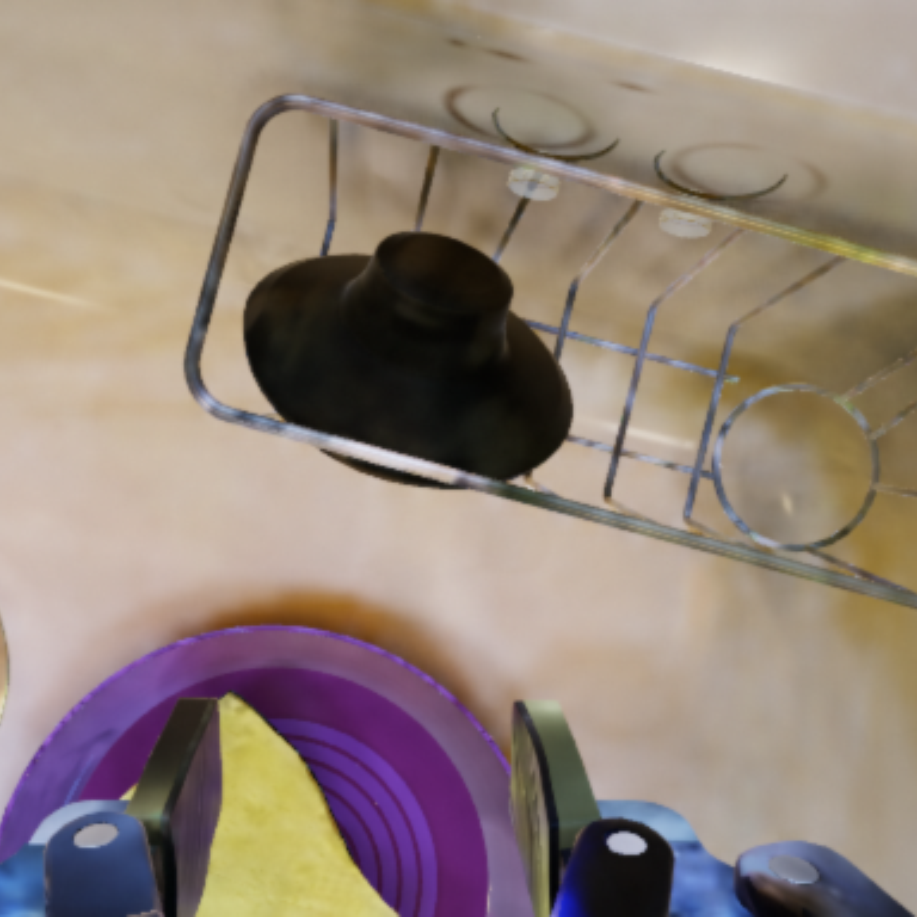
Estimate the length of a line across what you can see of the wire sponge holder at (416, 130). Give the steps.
Real size ≈ 7.1 cm
Edges: (575, 518), (663, 189)
Size in the image = sqrt((663 - 575)^2 + (518 - 189)^2) = 341 px
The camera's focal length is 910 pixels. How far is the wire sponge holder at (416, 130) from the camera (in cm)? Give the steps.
Depth = focal length * real size / size in the image = 910 * 7.1 / 341 = 18.9 cm
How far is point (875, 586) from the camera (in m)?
0.19
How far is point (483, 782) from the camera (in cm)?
32.2
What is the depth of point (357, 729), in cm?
32.8
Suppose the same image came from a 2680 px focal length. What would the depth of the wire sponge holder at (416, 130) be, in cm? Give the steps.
Depth = focal length * real size / size in the image = 2680 * 7.1 / 341 = 55.8 cm
